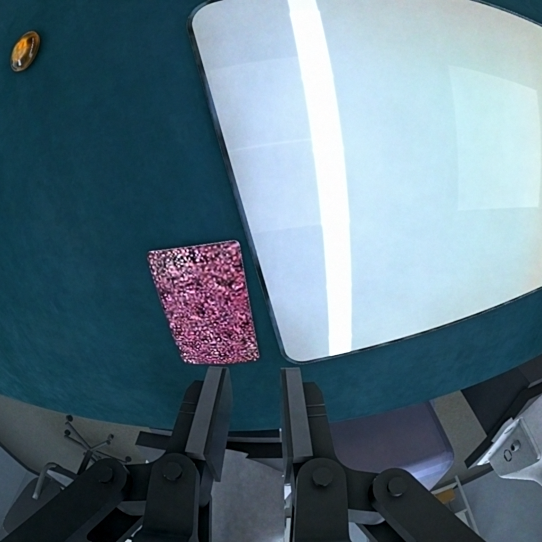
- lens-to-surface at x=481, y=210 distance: 5.1 in
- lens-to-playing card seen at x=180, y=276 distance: 6.0 in
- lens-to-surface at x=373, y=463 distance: 11.3 in
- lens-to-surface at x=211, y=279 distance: 6.0 in
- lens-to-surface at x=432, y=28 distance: 3.4 in
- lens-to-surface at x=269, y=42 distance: 3.8 in
